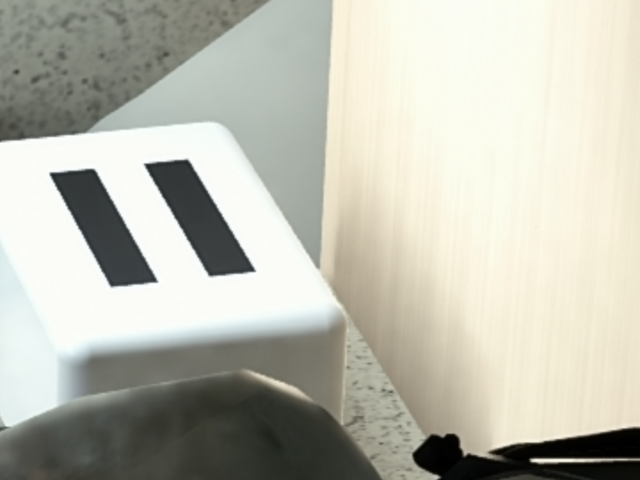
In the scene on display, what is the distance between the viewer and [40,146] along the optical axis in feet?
8.472

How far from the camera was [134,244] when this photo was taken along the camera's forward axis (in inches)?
97.70

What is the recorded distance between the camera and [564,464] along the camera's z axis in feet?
4.127

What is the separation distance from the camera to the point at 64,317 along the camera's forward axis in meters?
2.410

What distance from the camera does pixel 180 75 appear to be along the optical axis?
8.784 ft

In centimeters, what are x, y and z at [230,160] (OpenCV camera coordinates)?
(-5.2, -4.6, 257.7)

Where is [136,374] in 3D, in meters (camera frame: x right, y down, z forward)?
(-0.099, 0.072, 2.402)

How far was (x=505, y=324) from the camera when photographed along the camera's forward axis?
242.5 centimetres

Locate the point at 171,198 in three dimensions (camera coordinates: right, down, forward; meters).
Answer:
(-0.084, -0.024, 2.532)

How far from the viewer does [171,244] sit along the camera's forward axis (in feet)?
8.151

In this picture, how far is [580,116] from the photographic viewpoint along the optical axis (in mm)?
2276

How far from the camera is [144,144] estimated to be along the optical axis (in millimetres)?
2590
